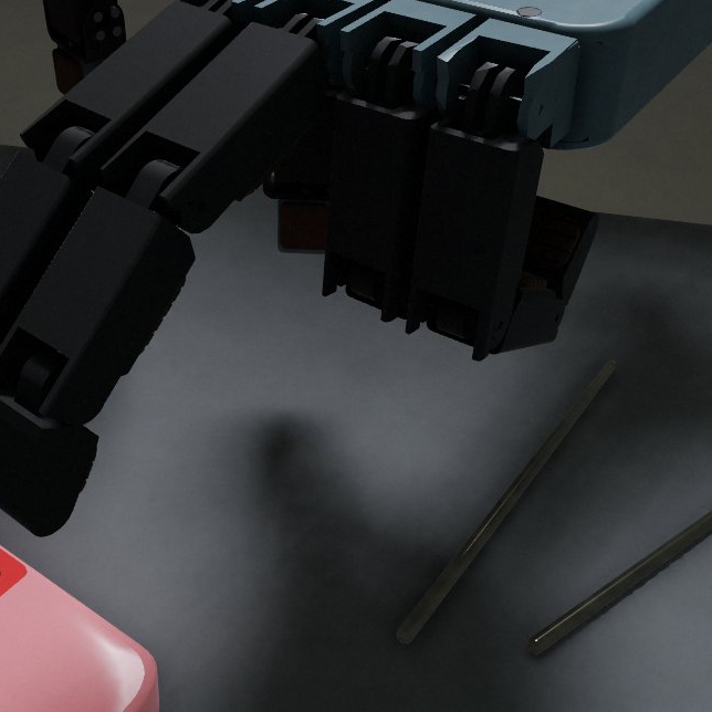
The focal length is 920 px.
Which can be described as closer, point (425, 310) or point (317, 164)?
point (425, 310)

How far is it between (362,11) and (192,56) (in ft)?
0.132

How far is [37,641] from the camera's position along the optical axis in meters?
0.270

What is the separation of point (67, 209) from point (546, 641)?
0.212 meters

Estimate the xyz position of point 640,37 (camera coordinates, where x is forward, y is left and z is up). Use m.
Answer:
(0.201, -0.063, 0.071)

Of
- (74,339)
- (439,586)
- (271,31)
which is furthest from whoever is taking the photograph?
(439,586)

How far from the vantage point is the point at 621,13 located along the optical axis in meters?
0.195

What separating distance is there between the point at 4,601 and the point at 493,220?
18.9 cm

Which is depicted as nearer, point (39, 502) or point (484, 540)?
point (39, 502)

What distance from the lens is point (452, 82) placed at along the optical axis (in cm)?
19.1

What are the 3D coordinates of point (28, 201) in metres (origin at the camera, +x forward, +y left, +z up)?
(0.198, 0.071, 0.034)

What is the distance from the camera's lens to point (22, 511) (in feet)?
0.621

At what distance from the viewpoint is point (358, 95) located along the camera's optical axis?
209mm

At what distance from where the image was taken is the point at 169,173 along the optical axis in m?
0.190

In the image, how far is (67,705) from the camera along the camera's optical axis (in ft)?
0.843

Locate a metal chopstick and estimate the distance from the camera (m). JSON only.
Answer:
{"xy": [484, 533], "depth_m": 0.341}

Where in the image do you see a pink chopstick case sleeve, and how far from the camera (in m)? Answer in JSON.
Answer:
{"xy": [23, 697], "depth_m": 0.258}

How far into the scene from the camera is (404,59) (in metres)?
0.197

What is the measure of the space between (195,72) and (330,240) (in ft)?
0.164
